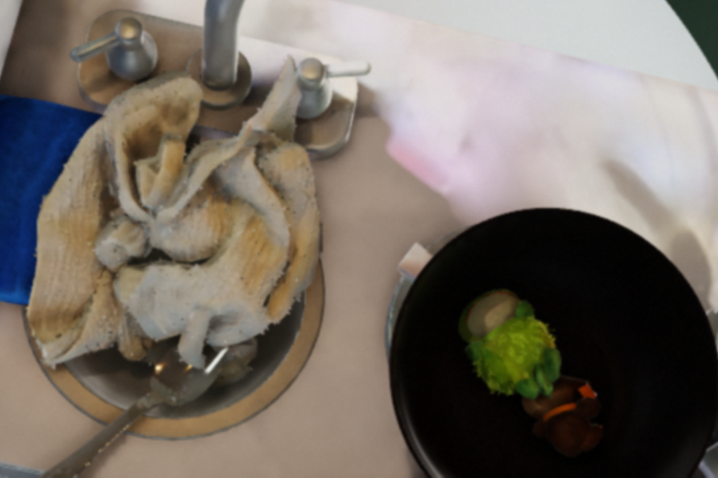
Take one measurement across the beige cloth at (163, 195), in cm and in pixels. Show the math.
Physical size: about 15.7 cm
Edges: (148, 80), (187, 363)
Apparent size = sqrt((187 - 148)^2 + (363 - 80)^2) = 286 px
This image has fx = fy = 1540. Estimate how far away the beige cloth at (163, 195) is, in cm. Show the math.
Distance = focal length * physical size / apparent size = 1540 * 15.7 / 286 = 84.5 cm
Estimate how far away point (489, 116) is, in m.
0.904
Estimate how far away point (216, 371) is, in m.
0.848
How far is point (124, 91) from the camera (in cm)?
86.3
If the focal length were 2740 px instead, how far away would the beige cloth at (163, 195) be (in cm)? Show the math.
Distance = focal length * physical size / apparent size = 2740 * 15.7 / 286 = 150.4 cm
